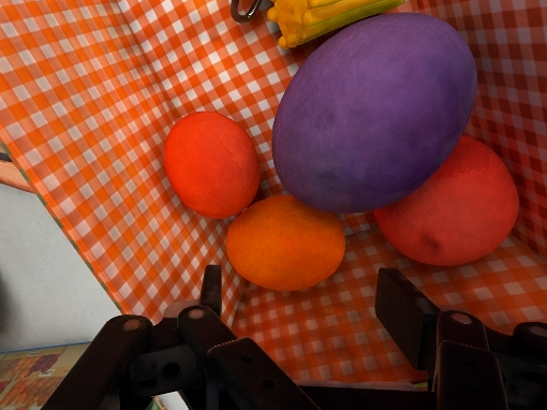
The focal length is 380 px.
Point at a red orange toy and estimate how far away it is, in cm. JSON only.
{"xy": [224, 181], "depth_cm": 17.0}
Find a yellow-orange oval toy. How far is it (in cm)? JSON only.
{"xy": [314, 239], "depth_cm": 17.5}
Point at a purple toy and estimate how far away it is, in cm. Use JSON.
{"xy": [366, 131], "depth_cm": 12.6}
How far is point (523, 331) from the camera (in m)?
0.11
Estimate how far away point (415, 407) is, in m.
0.08
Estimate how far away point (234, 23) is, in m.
0.18
